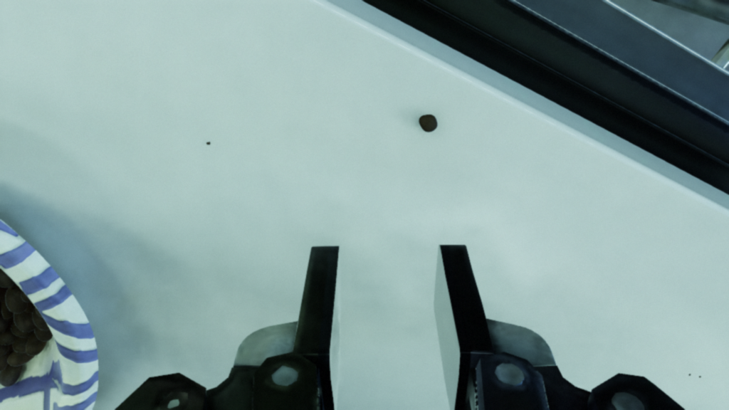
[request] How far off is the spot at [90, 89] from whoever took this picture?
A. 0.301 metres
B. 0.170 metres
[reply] B
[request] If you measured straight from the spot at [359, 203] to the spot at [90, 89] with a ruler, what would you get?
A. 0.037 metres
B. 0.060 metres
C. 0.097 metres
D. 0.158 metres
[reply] C
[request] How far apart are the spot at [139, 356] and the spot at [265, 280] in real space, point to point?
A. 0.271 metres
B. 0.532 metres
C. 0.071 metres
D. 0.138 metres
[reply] C
